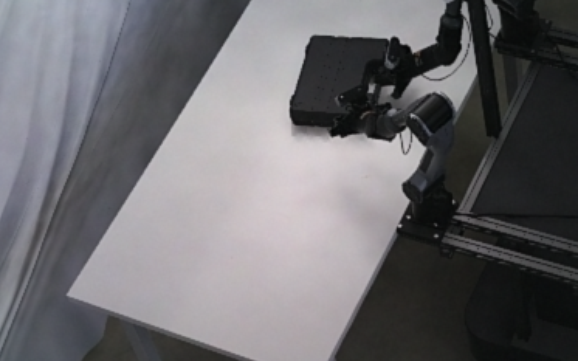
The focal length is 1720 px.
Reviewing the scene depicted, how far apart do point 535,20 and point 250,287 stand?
1004 millimetres

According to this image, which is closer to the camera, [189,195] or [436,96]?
[436,96]

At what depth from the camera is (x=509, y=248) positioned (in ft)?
13.660

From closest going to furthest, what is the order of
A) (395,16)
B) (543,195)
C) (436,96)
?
(436,96), (543,195), (395,16)

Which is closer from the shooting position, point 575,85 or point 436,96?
point 436,96

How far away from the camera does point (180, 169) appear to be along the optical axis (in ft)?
14.347

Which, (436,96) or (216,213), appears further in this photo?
(216,213)

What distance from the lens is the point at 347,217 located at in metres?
4.186

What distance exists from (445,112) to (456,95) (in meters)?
0.603

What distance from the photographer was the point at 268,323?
403.7 centimetres

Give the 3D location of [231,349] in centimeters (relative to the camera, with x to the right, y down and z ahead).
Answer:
(-13.4, 39.3, 401.0)

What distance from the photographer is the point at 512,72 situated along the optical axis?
15.901 ft

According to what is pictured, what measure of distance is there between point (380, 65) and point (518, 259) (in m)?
0.678

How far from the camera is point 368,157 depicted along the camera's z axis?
429.0cm

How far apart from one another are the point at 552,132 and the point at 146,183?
1.025 meters

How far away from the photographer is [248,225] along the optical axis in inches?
166.34

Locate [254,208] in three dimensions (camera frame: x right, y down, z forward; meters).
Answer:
(-0.084, 0.069, 4.254)

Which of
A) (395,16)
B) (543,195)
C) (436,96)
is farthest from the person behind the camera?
(395,16)

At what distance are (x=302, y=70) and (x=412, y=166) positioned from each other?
408 mm

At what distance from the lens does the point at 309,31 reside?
4587 millimetres

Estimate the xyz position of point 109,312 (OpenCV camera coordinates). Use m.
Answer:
(-0.433, 0.317, 4.150)

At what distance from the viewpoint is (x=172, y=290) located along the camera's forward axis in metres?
4.145

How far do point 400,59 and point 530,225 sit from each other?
530 millimetres
